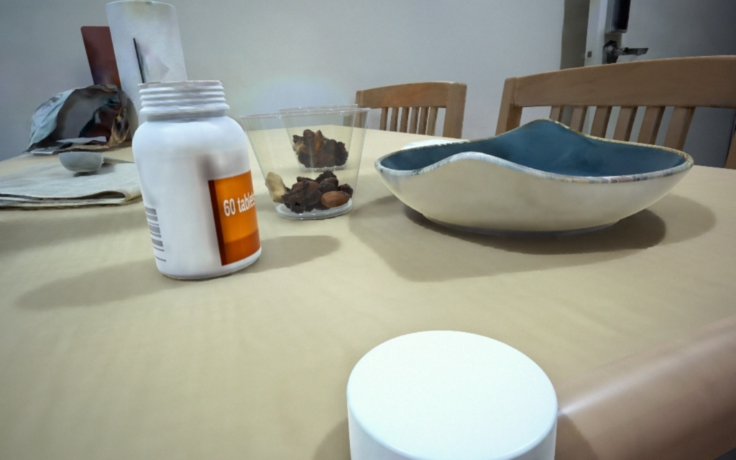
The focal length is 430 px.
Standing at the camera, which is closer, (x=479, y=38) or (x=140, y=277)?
(x=140, y=277)

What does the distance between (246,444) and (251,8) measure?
139.4 cm

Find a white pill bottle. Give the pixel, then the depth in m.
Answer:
(211, 225), 0.194 m

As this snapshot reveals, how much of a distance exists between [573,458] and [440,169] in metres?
0.133

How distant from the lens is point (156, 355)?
14.1 centimetres

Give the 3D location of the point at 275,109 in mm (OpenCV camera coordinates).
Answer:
(-291, -379, 1365)

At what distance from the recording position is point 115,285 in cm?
19.9

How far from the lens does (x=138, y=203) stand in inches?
14.68

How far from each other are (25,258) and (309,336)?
20.0cm

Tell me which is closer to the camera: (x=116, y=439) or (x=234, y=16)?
(x=116, y=439)

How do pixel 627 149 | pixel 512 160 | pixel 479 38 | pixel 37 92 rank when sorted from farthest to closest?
pixel 479 38, pixel 37 92, pixel 512 160, pixel 627 149

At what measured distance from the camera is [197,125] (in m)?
0.186

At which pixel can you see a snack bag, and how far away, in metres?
[108, 103], 1.008 metres

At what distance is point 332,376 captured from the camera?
12.5 cm

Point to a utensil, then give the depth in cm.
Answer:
(77, 162), 46.6 cm

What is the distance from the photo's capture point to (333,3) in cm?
135.2

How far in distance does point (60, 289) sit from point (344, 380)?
0.155 meters

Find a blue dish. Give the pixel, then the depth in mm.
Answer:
(481, 180), 202 mm

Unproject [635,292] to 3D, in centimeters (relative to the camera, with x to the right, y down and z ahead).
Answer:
(10.2, 2.4, 16.6)

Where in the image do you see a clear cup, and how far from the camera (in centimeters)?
[305,152], 26.5 centimeters

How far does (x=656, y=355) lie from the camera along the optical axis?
12.7 cm

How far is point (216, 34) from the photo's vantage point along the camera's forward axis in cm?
125.0
